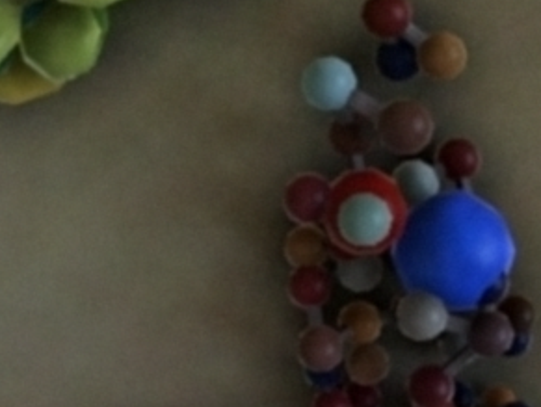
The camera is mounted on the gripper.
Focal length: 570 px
The molecule model at (454,259) appears at a camera distance of 9 cm.
In this image, the depth of the point at (222,197) is roughly 12 cm.
From the lens, the point at (162,179) is about 12 cm away.
In terms of distance to the camera, between the point at (482,8) and the point at (2,313) the larger belongs to the point at (2,313).
